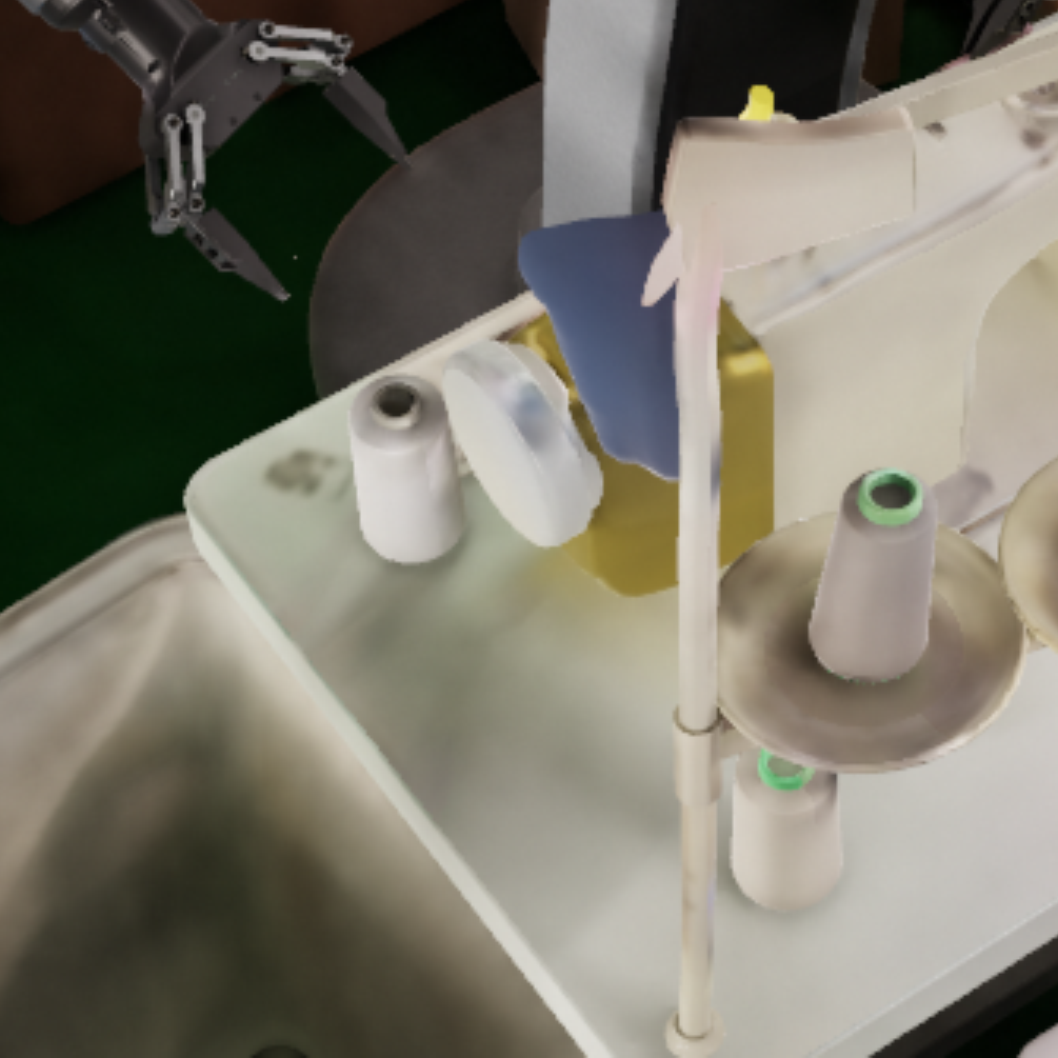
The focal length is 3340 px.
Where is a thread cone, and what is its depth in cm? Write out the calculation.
Location: (863, 642)
Endpoints: (824, 570), (931, 579)
Span in pixels = √((931 − 824)² + (579 − 570)²) = 107 px
Real span ≈ 4.7 cm
Distance = focal length × real span ÷ span in pixels = 3340 × 4.7 ÷ 107 = 146.7 cm
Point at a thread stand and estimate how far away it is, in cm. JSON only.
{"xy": [829, 168], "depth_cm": 123.9}
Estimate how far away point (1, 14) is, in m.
2.85
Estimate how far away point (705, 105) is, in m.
2.31
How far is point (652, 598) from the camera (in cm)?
192.0
